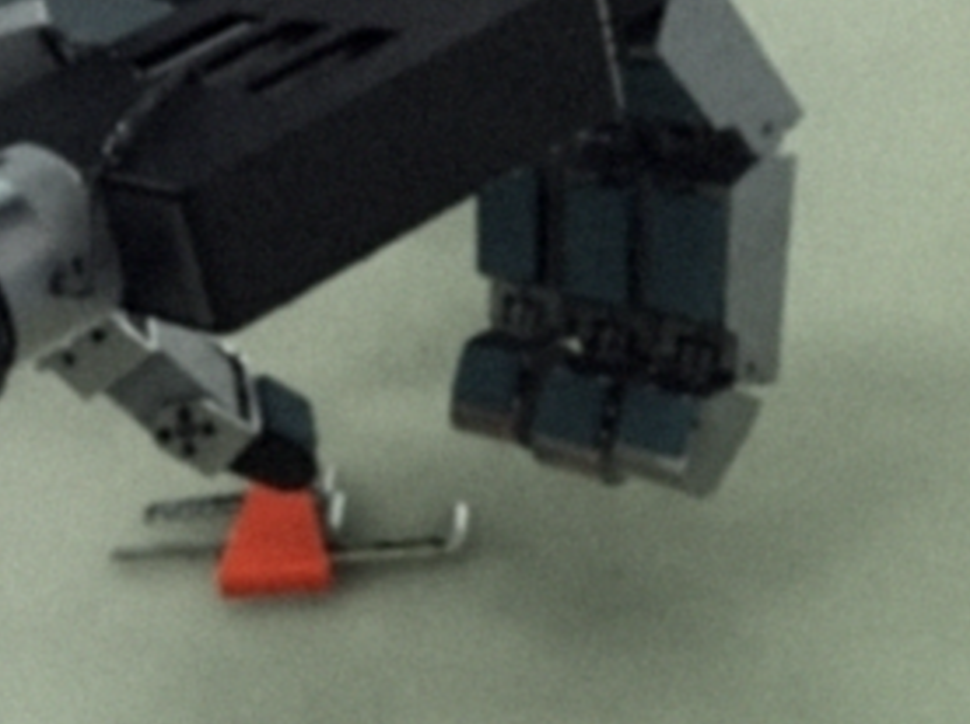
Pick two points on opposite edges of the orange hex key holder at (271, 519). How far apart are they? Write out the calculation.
Real size ≈ 2.5 cm
Opposite edges: (228, 542), (318, 535)
Size in the image = √((318 − 228)² + (542 − 535)²) = 90 px
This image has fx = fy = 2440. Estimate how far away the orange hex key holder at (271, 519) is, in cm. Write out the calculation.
Distance from the camera = focal length × real size / size in the image = 2440 × 2.5 / 90 = 67.8 cm
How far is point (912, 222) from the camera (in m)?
0.776
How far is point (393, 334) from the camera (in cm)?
77.2
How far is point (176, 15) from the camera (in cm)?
58.7
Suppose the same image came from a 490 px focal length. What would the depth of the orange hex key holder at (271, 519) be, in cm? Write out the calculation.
Distance from the camera = focal length × real size / size in the image = 490 × 2.5 / 90 = 13.6 cm
